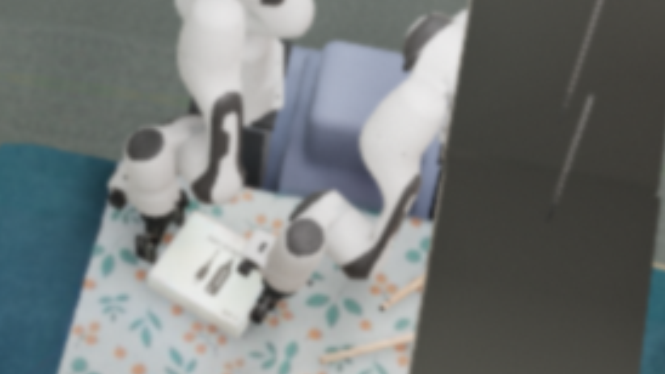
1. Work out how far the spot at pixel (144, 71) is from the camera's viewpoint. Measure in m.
About 5.54 metres.
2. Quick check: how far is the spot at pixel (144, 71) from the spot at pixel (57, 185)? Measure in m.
About 1.05 metres.
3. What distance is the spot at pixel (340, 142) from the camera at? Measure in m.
About 4.70 metres.
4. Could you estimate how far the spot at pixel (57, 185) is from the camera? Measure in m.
About 4.53 metres.
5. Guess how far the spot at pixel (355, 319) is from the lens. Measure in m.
About 4.45 metres.
